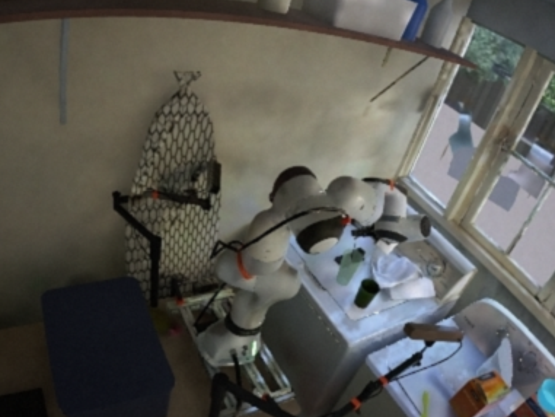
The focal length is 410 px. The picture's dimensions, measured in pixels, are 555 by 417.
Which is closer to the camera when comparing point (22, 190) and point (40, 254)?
point (22, 190)

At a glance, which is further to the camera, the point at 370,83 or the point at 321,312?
the point at 370,83

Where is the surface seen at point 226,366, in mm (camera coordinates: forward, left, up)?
(1317, 183, -536)

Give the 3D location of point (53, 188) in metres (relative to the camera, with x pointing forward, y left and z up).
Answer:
(1.260, 0.771, 0.081)

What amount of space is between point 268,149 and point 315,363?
35.00 inches

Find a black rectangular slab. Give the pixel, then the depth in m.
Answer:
[24,413], 0.953 m

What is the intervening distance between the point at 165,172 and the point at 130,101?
0.284m

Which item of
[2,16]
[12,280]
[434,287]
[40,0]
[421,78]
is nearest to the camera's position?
[2,16]

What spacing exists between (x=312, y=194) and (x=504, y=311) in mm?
1102

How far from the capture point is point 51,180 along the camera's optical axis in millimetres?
1239

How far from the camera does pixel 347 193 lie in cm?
92.0

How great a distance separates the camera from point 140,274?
162.1 centimetres

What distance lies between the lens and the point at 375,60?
1607mm

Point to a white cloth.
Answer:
(412,285)

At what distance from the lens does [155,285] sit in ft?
4.561

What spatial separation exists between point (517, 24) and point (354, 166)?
41.03 inches

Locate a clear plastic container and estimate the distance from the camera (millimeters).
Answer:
(498, 360), 1261 millimeters

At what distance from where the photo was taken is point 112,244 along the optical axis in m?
1.531

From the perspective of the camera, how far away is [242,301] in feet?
3.983

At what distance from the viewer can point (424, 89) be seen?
1860 mm
